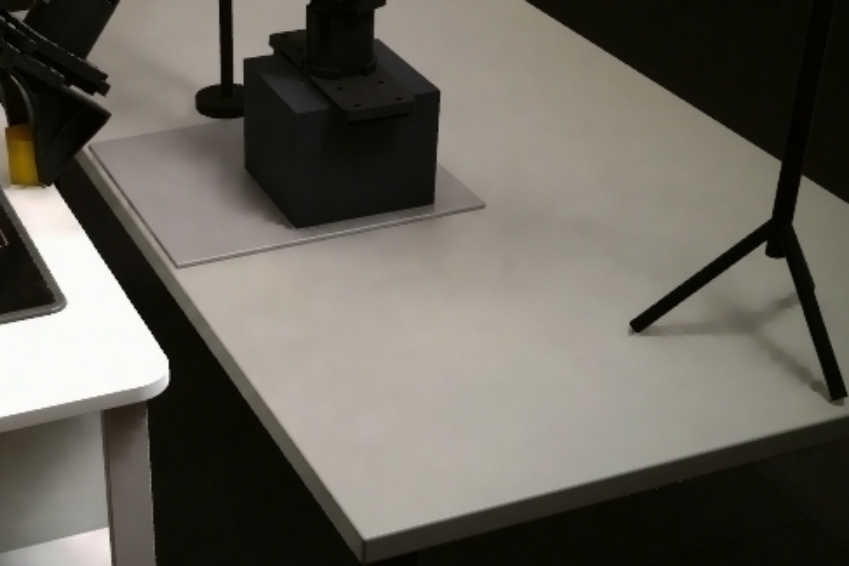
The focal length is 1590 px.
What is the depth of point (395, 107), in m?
1.395
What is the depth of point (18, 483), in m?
1.163
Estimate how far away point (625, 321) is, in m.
1.329
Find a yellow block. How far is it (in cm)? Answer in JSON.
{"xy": [16, 134], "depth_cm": 127.5}
